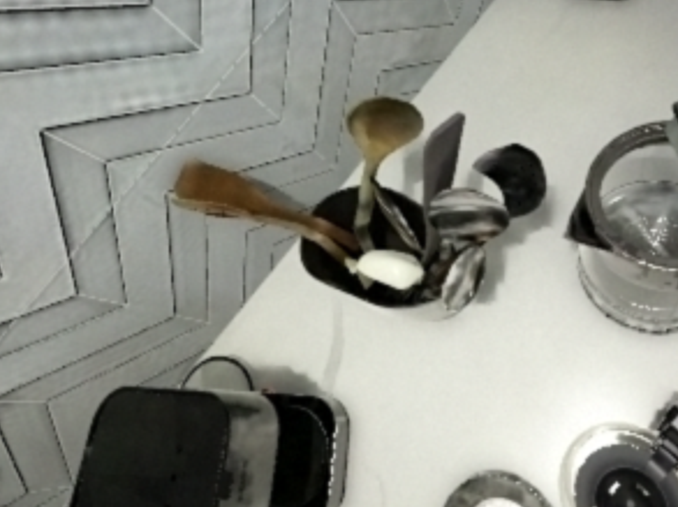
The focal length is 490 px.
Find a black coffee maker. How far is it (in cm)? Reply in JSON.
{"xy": [241, 454], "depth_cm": 43.9}
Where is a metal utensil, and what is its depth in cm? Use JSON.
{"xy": [466, 288], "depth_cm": 45.4}
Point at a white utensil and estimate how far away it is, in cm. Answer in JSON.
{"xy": [382, 269], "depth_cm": 49.0}
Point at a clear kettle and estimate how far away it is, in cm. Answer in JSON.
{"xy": [672, 241], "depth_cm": 50.9}
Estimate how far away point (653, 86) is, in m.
0.662
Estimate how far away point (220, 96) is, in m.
0.549
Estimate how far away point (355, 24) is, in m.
0.633
